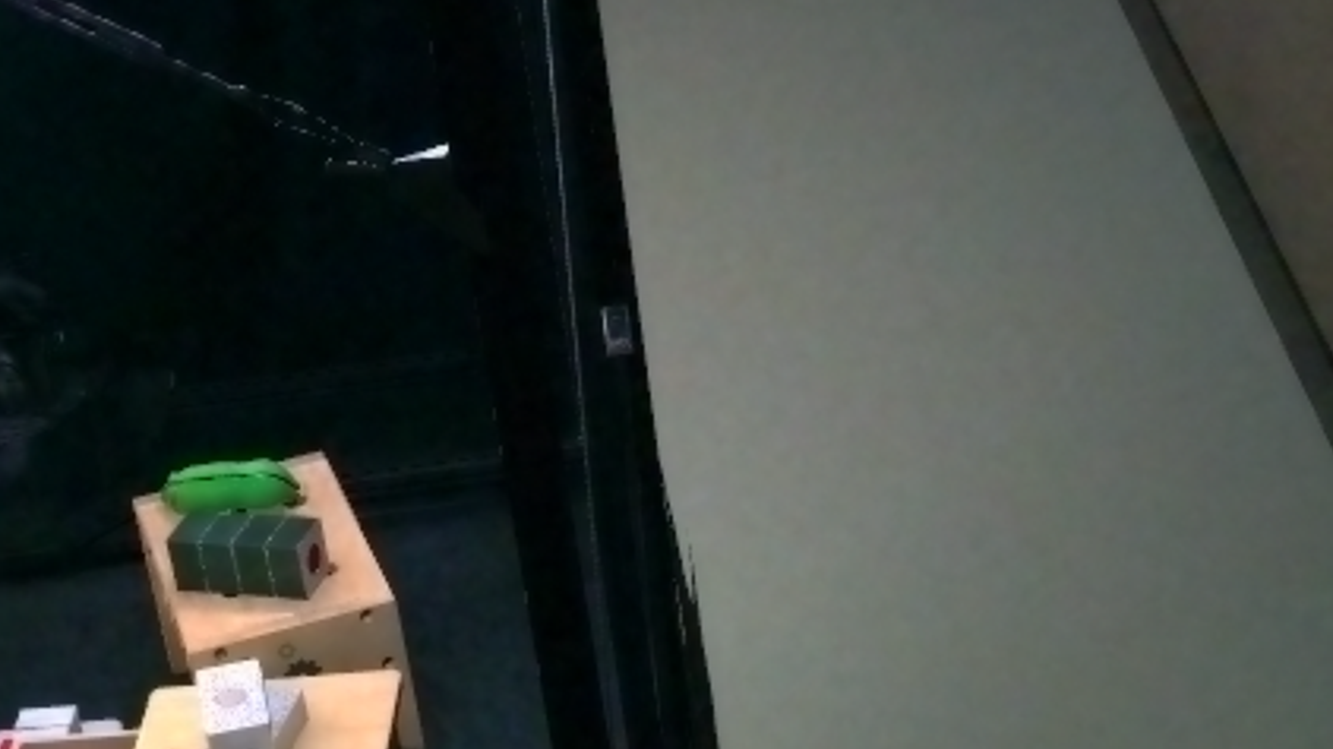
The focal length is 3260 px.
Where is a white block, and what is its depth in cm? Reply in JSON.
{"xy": [222, 690], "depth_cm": 183.0}
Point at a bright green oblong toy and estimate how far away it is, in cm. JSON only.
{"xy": [254, 491], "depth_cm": 203.8}
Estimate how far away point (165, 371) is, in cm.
249.2
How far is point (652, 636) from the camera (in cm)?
206.2
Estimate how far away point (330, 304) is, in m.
2.43
